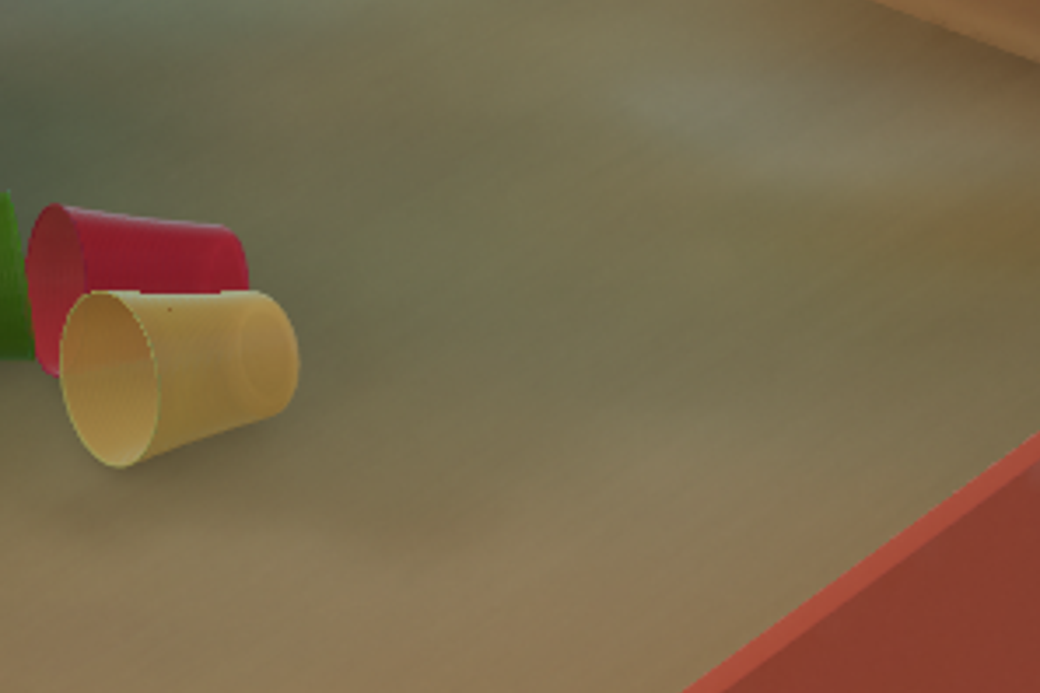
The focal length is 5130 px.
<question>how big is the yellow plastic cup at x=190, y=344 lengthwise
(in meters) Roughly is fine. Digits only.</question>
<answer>0.1</answer>
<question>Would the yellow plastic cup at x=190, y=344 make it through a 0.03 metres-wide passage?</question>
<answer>No</answer>
